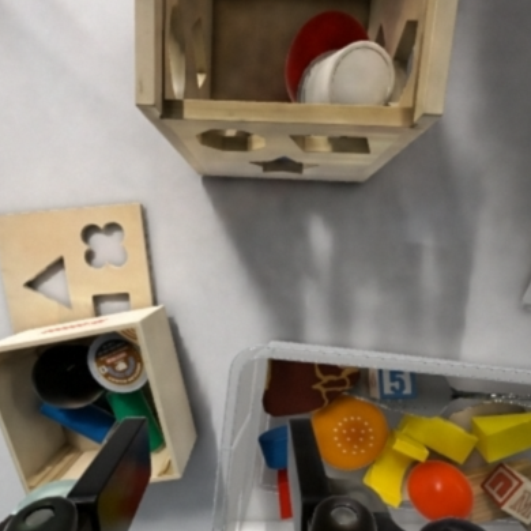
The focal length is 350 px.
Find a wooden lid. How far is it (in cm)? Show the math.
Pixel: (22, 249)
Edges: (2, 275), (148, 248)
Span in pixels = sqrt((148 - 2)**2 + (275 - 248)**2) = 148 px
True span ~ 13.5 cm
Distance from the camera = focal length * true span / span in pixels = 350 * 13.5 / 148 = 31.9 cm
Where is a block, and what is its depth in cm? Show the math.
Pixel: (519, 489)
Edges: (501, 509), (527, 479)
Span in pixels = sqrt((527 - 501)**2 + (509 - 479)**2) = 40 px
True span ~ 3.3 cm
Distance from the camera = focal length * true span / span in pixels = 350 * 3.3 / 40 = 28.9 cm
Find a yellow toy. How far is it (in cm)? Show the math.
Pixel: (518, 436)
Edges: (512, 414), (515, 453)
Span in pixels = sqrt((515 - 512)**2 + (453 - 414)**2) = 39 px
True span ~ 3.2 cm
Distance from the camera = focal length * true span / span in pixels = 350 * 3.2 / 39 = 28.7 cm
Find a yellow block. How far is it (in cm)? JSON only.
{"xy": [420, 429], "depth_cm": 31.3}
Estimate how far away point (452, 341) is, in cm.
31.7
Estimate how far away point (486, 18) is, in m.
0.273
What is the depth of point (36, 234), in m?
0.310
